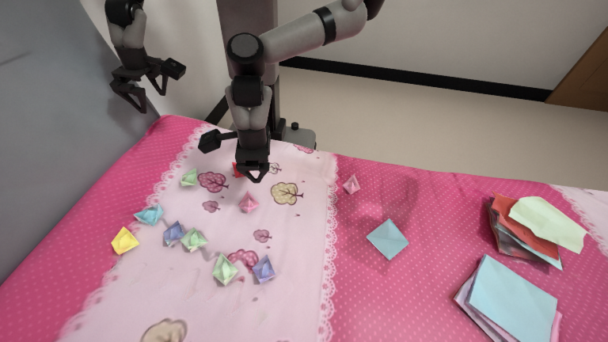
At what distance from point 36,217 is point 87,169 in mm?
133

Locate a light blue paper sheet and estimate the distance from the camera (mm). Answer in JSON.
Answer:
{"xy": [503, 305], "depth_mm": 492}

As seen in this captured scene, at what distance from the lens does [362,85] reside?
2.145 meters

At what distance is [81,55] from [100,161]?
0.249 metres

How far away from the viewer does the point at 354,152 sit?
5.041 ft

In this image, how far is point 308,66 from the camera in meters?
2.272

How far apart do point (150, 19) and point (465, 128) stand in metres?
1.960

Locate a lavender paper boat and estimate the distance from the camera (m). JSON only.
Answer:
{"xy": [263, 271], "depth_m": 0.509}

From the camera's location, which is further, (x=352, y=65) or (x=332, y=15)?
(x=352, y=65)

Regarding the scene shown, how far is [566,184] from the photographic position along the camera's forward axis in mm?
1443

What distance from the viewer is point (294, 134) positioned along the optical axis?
130.1cm

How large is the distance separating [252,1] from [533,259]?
967 mm

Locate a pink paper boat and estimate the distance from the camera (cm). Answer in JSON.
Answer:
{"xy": [247, 203], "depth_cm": 61.6}

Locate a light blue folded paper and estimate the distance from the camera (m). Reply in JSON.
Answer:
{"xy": [385, 242], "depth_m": 0.587}

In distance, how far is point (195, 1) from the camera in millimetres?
1221

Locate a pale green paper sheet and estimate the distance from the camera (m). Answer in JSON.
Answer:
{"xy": [544, 222], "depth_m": 0.594}

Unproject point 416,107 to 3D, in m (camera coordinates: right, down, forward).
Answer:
(0.885, -0.500, 1.943)

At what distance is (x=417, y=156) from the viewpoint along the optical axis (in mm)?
1543

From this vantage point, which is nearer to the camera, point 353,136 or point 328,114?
point 353,136

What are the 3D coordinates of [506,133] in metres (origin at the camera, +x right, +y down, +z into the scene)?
(1.442, -0.268, 1.766)

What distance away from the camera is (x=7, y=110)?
0.457 m
